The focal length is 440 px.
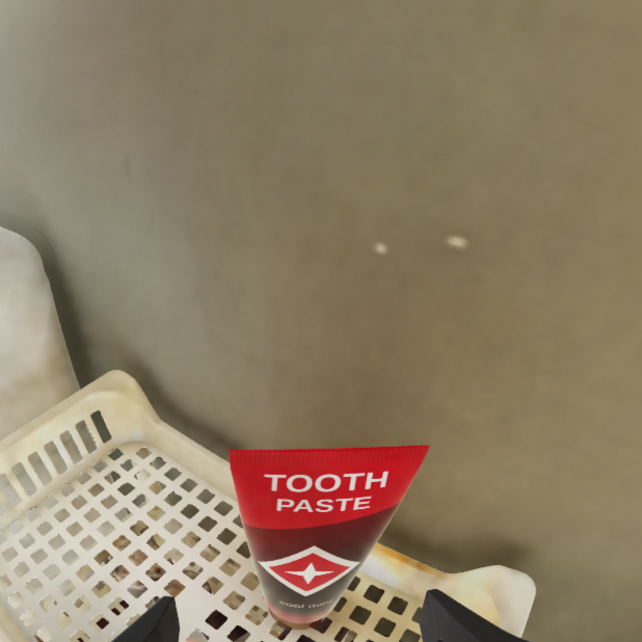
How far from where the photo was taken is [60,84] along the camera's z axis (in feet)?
0.67

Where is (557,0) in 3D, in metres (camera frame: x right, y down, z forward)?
(0.068, -0.086, 0.085)

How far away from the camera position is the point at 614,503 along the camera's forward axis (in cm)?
13.9

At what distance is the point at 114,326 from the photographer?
282 mm

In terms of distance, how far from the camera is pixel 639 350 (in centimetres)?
11.5

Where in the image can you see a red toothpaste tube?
[315,555]

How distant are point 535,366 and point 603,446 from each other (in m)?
0.04

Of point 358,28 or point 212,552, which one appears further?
point 212,552

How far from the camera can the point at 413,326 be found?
0.518ft

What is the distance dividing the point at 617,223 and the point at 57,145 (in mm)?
300

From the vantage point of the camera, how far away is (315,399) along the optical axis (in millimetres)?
202

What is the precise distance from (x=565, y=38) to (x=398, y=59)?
5.2 centimetres

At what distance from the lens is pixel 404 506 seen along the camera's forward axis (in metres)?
0.20

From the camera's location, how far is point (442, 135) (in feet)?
0.40

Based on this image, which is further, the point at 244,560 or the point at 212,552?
the point at 212,552

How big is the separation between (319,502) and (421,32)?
14.1 centimetres

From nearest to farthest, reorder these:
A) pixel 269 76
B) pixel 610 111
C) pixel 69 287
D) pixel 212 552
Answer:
pixel 610 111
pixel 269 76
pixel 69 287
pixel 212 552

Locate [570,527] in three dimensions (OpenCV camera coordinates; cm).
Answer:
(11.0, 8.9, 15.4)
